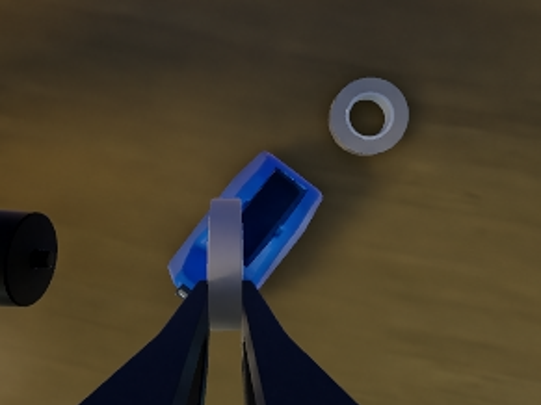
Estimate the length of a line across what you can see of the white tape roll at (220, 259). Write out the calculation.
Physical span: about 4.1 cm
Edges: (225, 199), (225, 330)
Apparent span = 330 - 199 = 131 px
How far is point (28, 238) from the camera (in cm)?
9.0
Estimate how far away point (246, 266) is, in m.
0.21
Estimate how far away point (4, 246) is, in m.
0.08
